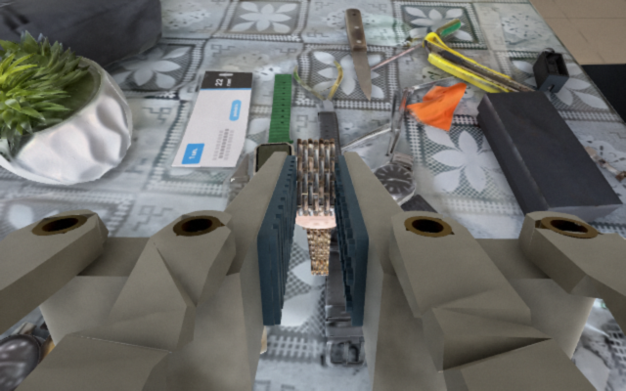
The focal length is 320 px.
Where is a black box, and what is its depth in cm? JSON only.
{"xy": [535, 162], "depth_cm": 29.7}
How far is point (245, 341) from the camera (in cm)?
4.4
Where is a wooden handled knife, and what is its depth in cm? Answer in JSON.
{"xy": [364, 66], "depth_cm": 42.9}
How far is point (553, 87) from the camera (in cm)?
39.9
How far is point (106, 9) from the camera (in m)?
0.394
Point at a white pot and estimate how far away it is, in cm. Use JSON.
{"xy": [55, 119], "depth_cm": 27.0}
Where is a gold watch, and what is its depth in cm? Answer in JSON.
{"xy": [311, 195], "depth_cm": 10.1}
